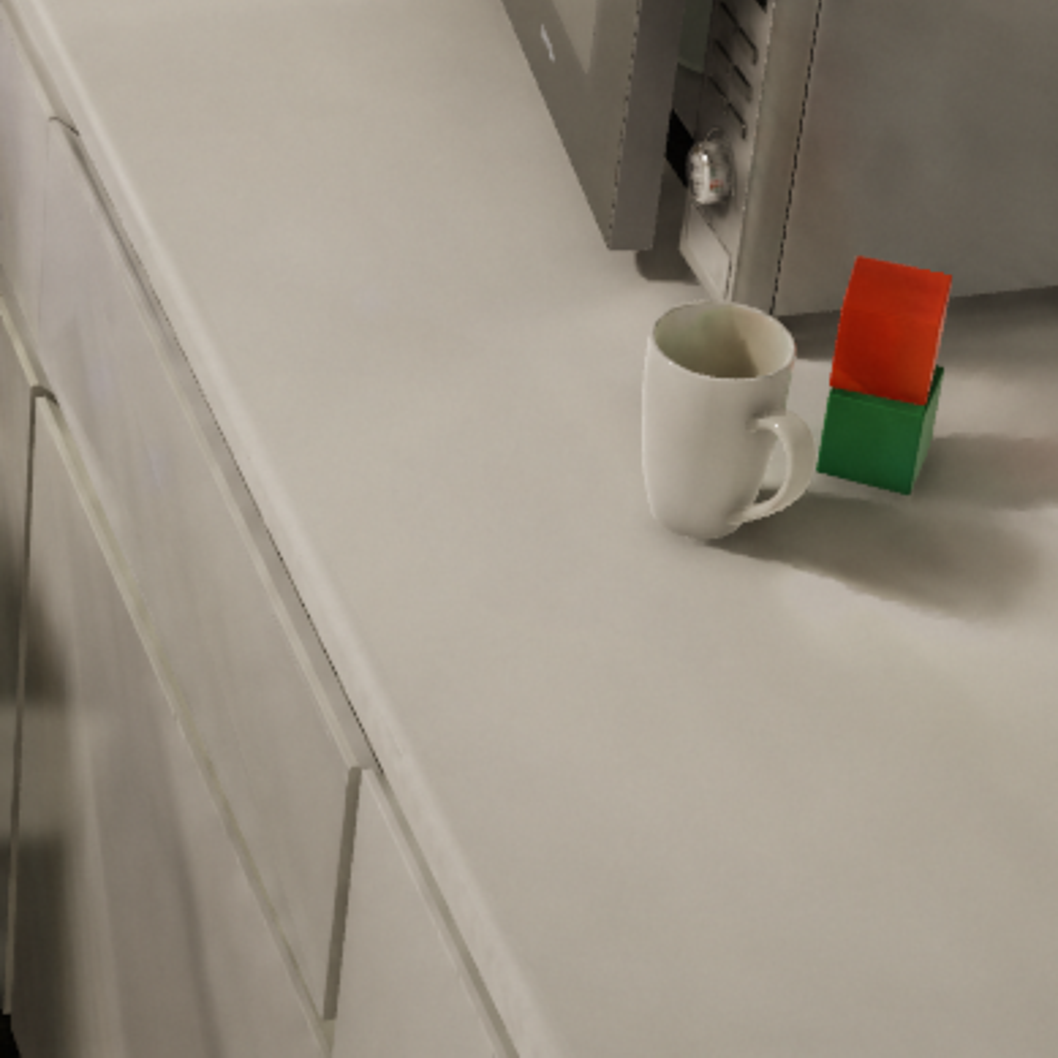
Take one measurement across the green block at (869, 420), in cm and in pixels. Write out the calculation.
Real size ~ 5.6 cm
Opposite edges: (826, 412), (932, 432)
Size in pixels = sqrt((932 - 826)**2 + (432 - 412)**2) = 108 px
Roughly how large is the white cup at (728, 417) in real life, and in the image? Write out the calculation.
Real size ~ 11.3 cm
Opposite edges: (728, 301), (728, 533)
Size in pixels = 533 - 301 = 232 px
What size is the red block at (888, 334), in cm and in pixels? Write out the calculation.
Real size ~ 6.8 cm
Opposite edges: (876, 396), (903, 264)
Size in pixels = sqrt((903 - 876)**2 + (396 - 264)**2) = 135 px
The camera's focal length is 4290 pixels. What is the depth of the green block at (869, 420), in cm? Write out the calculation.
Distance = focal length * real size / size in pixels = 4290 * 5.6 / 108 = 222.4 cm
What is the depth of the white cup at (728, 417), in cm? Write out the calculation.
Distance = focal length * real size / size in pixels = 4290 * 11.3 / 232 = 209.0 cm
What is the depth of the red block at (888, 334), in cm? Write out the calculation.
Distance = focal length * real size / size in pixels = 4290 * 6.8 / 135 = 216.1 cm
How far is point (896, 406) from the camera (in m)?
2.126
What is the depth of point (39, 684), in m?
2.637
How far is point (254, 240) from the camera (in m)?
2.259
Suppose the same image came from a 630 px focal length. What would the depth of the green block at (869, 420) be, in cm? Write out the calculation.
Distance = focal length * real size / size in pixels = 630 * 5.6 / 108 = 32.7 cm
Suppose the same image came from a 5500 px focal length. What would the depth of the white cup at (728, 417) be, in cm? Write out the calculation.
Distance = focal length * real size / size in pixels = 5500 * 11.3 / 232 = 267.9 cm
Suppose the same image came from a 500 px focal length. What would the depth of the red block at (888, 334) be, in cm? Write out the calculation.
Distance = focal length * real size / size in pixels = 500 * 6.8 / 135 = 25.2 cm
